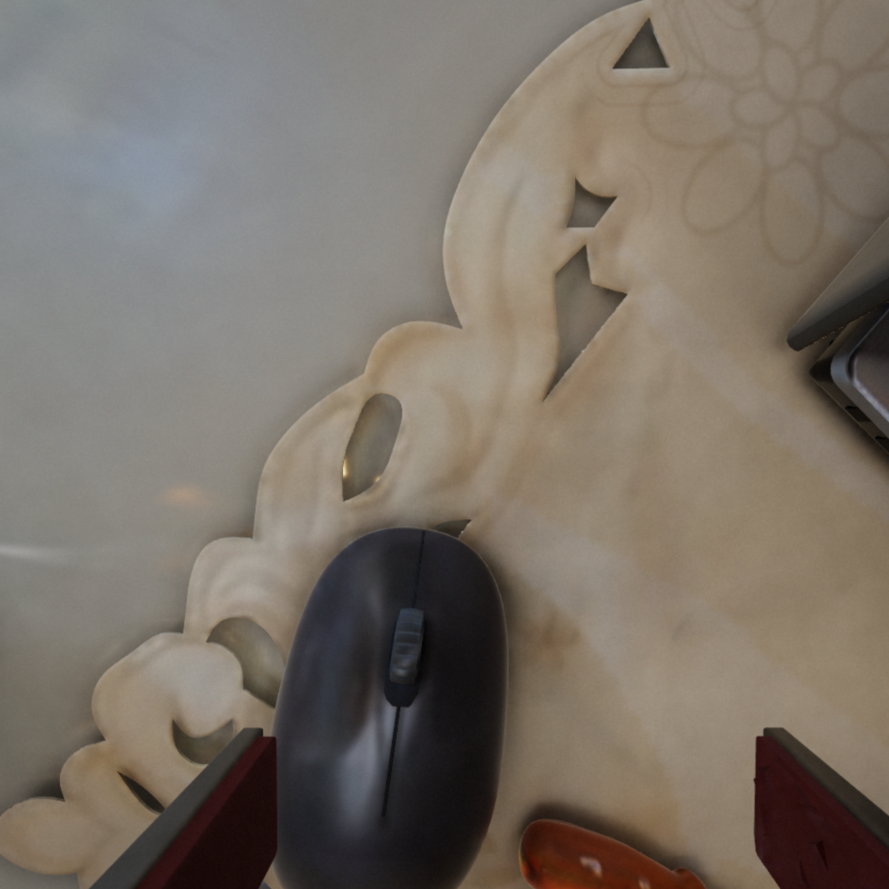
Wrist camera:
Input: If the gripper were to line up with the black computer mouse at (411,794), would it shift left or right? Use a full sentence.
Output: To bring the tool in line with the black computer mouse, nudge it left.
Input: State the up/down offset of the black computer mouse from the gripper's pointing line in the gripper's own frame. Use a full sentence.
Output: In the wrist camera image, the vertical offset of the black computer mouse from the gripper's pointing line is 1.9 centimetres down.
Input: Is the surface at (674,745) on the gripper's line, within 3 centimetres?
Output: No.
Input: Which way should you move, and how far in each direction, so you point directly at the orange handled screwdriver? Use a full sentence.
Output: To line the gripper up with the orange handled screwdriver, it should move 2.3 centimetres right and 6.2 centimetres down.
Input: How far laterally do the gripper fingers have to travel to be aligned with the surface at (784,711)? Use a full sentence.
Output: Lining my fingers up with the surface at (784,711) takes a sideways move of 9.8 centimetres right.
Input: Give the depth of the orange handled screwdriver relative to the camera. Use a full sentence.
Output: The distance from the camera to the orange handled screwdriver is 13.1 centimetres.
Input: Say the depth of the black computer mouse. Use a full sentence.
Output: From the lens, the black computer mouse is about 10.2 centimetres away.
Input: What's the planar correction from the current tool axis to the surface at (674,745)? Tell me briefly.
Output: Go 6.0 centimetres right and 3.9 centimetres down.
